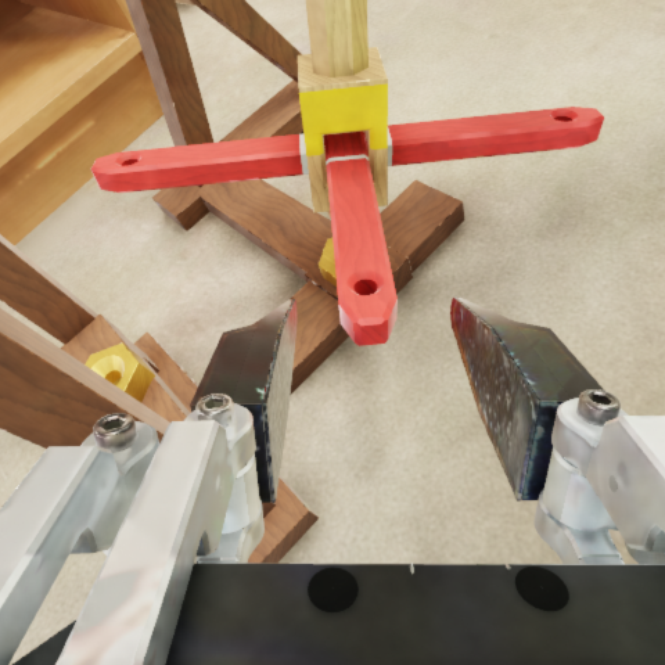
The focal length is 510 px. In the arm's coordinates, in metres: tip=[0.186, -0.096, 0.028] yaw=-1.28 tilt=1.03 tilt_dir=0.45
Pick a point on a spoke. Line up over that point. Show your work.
Spoke: pixel (477, 133)
Going straight down, the gripper lands at: (428, 451)
Error right in the image ≈ 0.042 m
Error up in the image ≈ 0.110 m
Image right, in the arm's axes = (cos(yaw), sin(yaw)) = (cos(-1.28), sin(-1.28)) = (0.287, -0.958)
Image up, in the arm's axes = (-sin(yaw), cos(yaw)) = (0.958, 0.287)
Move = error right · image right + error up · image up = 0.042 · (0.287, -0.958) + 0.110 · (0.958, 0.287) = (0.117, -0.009) m
Target = tip + move = (0.186, -0.096) + (0.117, -0.009) = (0.303, -0.105) m
Distance to move = √(0.117² + (-0.009)²) = 0.117 m
Lined up before moving (within 0.02 m)? 0.117 ≥ 0.02, so no
